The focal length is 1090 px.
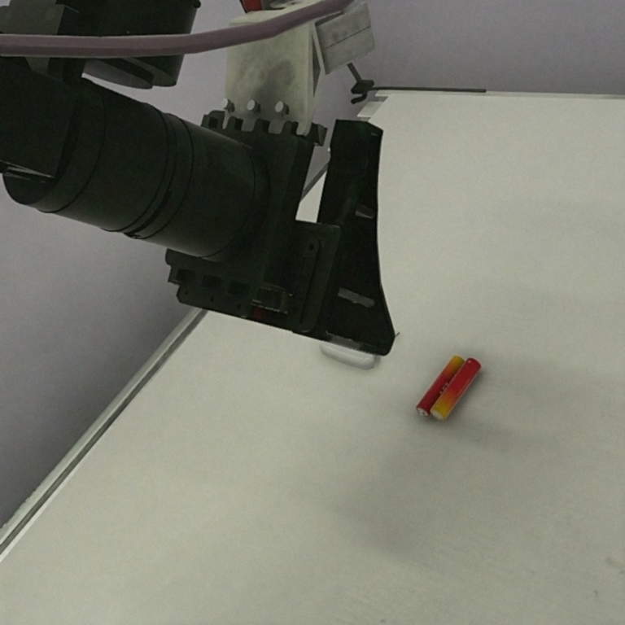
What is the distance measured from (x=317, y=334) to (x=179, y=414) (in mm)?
299

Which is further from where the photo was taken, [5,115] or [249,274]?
[249,274]

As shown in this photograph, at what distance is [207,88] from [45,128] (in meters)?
0.502

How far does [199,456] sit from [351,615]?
0.185 m

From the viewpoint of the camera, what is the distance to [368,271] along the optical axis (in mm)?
537

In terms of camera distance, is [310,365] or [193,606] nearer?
[193,606]

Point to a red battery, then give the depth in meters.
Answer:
(446,407), 0.647 meters

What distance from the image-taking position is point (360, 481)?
0.647 metres

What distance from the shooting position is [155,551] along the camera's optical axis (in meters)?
0.681

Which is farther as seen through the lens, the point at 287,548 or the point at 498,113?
the point at 498,113

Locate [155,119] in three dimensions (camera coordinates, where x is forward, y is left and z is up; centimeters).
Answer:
(45.5, 6.6, 8.1)

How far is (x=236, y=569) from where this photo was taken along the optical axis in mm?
641

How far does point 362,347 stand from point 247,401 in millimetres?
219

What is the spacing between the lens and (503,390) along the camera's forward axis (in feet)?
2.125

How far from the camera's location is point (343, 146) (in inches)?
19.64

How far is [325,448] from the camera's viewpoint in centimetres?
67.9

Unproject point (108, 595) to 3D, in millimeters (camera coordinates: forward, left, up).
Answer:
(673, 126, -175)

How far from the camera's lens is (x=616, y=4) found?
2.542 ft
